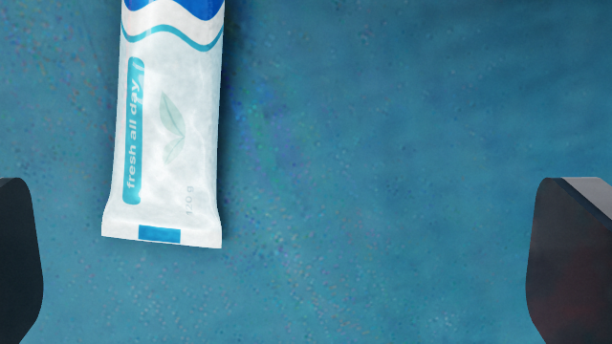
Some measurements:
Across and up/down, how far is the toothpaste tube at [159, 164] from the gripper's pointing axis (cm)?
5.5 left, then 4.0 down
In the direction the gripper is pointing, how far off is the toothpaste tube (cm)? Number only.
15.8
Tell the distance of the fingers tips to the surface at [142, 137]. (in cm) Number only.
16.9
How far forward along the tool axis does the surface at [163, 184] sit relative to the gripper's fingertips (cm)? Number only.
16.1
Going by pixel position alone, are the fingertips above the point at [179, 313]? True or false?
true
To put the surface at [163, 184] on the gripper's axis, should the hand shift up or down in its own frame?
down
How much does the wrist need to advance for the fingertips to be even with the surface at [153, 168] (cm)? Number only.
15.9
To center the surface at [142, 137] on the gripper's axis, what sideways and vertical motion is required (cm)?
6.1 left, then 2.8 down
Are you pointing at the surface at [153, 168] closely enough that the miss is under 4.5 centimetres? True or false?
false
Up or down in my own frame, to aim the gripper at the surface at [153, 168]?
down
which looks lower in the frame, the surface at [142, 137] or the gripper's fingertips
the gripper's fingertips
